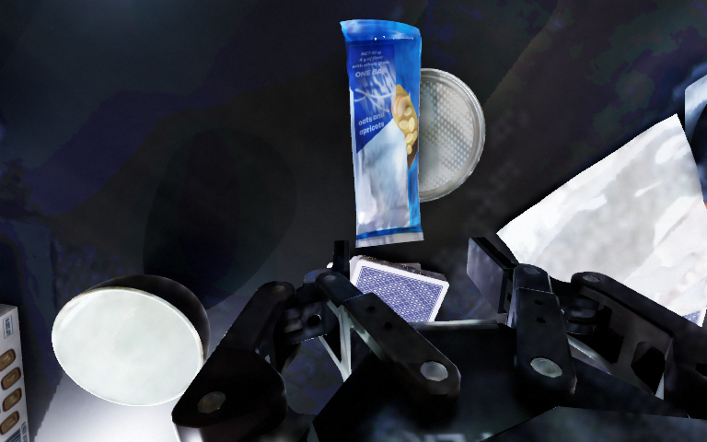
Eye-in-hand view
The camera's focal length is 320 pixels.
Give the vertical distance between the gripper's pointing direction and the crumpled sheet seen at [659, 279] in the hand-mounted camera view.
down by 8.0 cm
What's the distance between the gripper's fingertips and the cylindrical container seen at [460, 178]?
8.3 cm
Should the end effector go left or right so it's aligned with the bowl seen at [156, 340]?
left
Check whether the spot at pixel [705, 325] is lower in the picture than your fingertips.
yes
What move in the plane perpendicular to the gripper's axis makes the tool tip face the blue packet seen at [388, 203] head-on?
left by 0.5 cm, up by 1.5 cm
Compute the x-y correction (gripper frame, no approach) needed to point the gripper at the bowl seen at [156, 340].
left by 21.6 cm, down by 13.7 cm
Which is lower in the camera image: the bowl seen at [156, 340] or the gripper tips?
the bowl seen at [156, 340]
